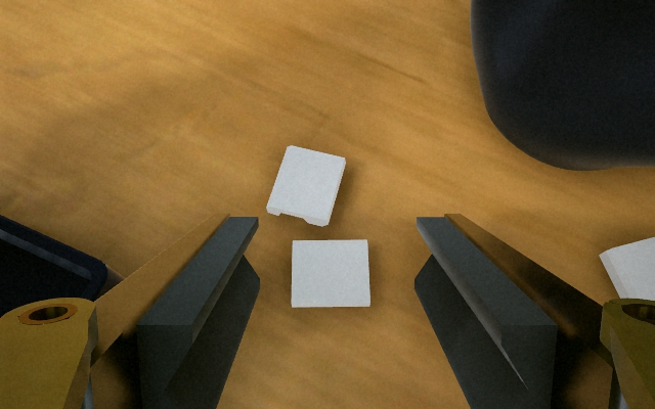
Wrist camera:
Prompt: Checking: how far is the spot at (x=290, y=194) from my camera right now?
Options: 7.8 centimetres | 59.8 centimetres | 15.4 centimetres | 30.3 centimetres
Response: 15.4 centimetres

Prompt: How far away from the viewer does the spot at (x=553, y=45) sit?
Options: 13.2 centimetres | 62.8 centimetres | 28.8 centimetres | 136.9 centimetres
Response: 13.2 centimetres

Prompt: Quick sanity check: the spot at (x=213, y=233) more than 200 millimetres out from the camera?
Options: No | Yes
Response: No

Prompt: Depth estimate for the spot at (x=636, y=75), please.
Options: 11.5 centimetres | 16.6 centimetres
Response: 11.5 centimetres

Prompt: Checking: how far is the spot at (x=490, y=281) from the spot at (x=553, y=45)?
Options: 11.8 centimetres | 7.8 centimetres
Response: 7.8 centimetres

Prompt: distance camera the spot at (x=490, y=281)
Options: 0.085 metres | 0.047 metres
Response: 0.085 metres

